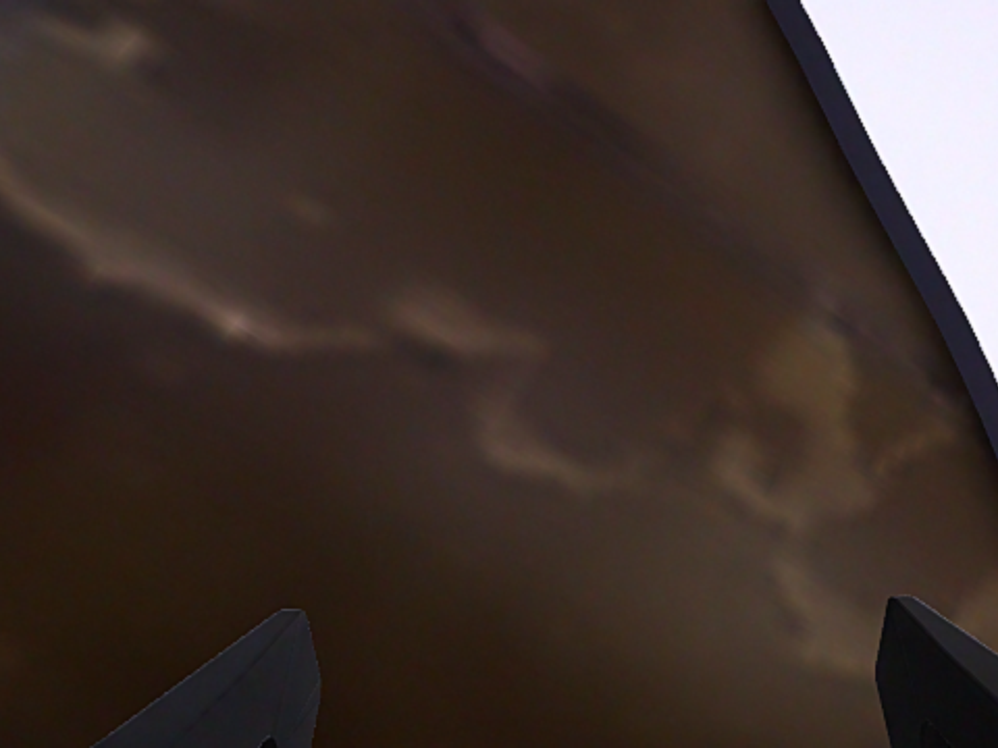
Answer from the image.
- To line the hand up with the point at column 564, row 111, how far left or right, and how far up or down?
- left: 0.7 cm, then up: 4.2 cm
- How much up-down offset separates the point at column 770, row 242 from the TCP's approach line in the tool frame?
- up: 1.0 cm
- Per the end effector's camera, does it need to go up or down to point at the point at column 734, row 665?
- down
- Which way is the point at column 770, row 242 from the gripper, left or right?
- right
- What's the horizontal offset of the point at column 734, row 665 from the tool tip in this view?
- right: 3.2 cm
- How far must I push the gripper forward so the fingertips line up with the point at column 734, row 665?
- ~6.2 cm
